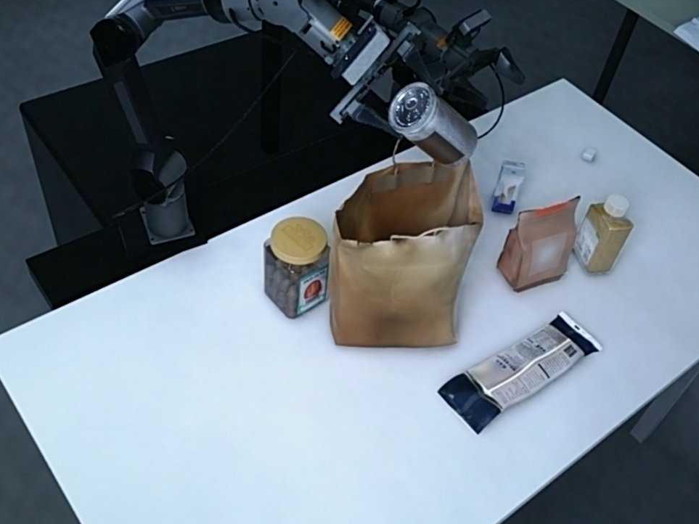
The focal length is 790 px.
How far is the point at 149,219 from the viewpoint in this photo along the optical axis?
137.7 centimetres

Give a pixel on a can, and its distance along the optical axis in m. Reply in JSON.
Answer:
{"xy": [438, 128], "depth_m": 1.041}

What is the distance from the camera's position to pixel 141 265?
1.442m

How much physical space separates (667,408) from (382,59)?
54.63 inches

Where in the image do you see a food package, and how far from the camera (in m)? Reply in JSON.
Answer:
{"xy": [554, 348], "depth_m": 1.336}

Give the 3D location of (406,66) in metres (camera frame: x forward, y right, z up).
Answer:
(1.578, 0.116, 0.395)

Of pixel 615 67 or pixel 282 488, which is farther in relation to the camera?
pixel 615 67

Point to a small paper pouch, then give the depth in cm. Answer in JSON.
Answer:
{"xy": [533, 262], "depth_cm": 139.6}

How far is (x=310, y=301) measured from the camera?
4.399ft

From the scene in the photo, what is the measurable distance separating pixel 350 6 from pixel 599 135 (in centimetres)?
63.0

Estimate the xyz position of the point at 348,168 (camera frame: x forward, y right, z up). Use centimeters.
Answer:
(165.8, -0.1, 19.9)

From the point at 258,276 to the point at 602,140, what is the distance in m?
0.864

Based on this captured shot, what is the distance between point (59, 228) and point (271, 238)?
90.6 centimetres

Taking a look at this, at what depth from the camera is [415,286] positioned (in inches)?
46.93

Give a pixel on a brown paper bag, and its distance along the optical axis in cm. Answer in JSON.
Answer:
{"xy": [375, 249], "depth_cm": 114.0}

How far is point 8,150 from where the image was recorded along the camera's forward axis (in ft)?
8.587

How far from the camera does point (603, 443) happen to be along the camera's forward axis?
2.110m

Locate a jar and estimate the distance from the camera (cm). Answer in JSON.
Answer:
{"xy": [289, 287], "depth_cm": 128.1}

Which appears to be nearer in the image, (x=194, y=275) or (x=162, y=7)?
(x=162, y=7)

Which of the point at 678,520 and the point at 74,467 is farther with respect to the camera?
the point at 678,520

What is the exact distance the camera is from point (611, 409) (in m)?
1.296

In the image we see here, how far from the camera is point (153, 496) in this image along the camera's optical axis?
3.715 feet
